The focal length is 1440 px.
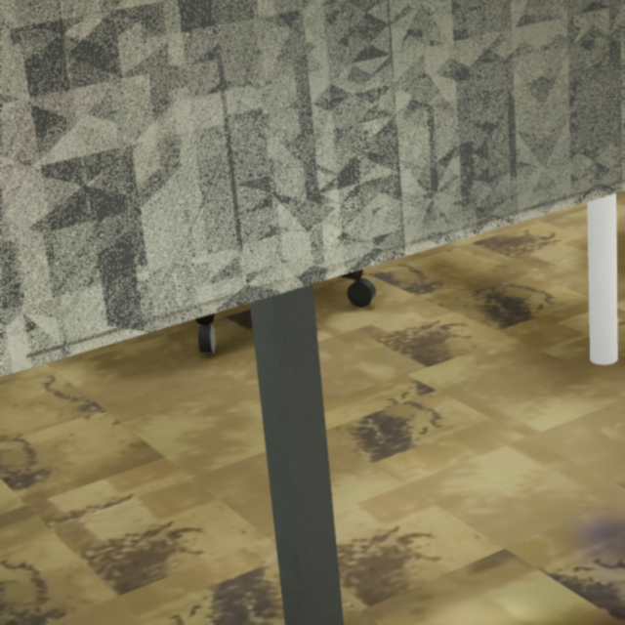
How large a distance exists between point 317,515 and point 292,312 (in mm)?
205

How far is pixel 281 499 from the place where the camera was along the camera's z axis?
134.0cm

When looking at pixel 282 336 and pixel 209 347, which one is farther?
pixel 209 347

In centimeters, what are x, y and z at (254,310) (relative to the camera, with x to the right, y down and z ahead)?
(-5.2, -0.2, 128.3)

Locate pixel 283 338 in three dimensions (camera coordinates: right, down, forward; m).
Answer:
(-0.025, 0.023, 1.266)

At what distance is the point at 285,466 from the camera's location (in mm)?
1314

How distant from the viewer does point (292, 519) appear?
133.1 centimetres

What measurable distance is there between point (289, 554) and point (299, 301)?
0.255m

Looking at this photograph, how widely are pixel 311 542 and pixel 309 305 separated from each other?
233 millimetres

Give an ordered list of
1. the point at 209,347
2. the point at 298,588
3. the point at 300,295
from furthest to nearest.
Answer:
the point at 209,347 → the point at 298,588 → the point at 300,295

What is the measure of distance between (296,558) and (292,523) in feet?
0.119

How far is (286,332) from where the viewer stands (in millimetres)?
1266

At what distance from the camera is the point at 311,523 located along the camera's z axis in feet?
4.394

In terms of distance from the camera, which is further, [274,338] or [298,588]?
[298,588]

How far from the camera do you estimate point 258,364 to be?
1306mm

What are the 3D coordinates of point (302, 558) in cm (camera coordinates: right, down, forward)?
(-1.0, 22.9, 134.5)

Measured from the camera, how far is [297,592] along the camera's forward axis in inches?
53.75

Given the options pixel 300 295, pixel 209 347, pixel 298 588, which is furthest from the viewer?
pixel 209 347

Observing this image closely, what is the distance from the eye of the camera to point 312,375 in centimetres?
129.3

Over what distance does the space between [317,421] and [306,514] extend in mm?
91

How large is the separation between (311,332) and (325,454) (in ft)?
0.403

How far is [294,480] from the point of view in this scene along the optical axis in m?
1.315
